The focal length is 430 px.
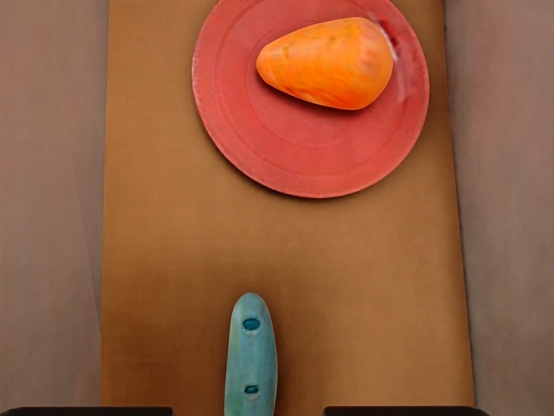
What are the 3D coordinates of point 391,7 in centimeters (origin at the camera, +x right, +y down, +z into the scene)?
(4.7, -8.3, 17.8)

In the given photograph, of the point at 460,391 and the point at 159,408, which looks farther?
the point at 460,391

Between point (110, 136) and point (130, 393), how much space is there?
101 mm

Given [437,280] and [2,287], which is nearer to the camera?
[2,287]

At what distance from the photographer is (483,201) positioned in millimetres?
165

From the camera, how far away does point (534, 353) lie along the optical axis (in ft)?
0.441

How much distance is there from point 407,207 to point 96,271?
0.127 m

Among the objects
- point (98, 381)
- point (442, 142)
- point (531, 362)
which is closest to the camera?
point (531, 362)

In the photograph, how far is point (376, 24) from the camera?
179mm

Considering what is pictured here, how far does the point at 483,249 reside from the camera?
16.5 cm

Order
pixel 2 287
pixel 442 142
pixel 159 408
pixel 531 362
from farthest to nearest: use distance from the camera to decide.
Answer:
1. pixel 442 142
2. pixel 531 362
3. pixel 2 287
4. pixel 159 408

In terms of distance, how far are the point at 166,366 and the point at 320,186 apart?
0.091 meters

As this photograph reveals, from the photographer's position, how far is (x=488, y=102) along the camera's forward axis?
159mm

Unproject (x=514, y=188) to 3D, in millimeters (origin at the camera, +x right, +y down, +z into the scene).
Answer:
(79, -6, 144)

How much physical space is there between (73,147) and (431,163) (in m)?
0.143

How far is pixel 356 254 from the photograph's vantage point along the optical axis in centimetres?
17.6

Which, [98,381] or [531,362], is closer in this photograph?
[531,362]

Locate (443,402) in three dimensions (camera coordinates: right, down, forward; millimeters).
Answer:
(67, 78, 174)

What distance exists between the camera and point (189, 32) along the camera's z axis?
0.181 metres

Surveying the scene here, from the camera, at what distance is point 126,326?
16.7 cm

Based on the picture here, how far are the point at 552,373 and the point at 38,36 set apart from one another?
0.179 metres

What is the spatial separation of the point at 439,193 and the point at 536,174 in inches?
2.22

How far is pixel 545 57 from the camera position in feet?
0.415
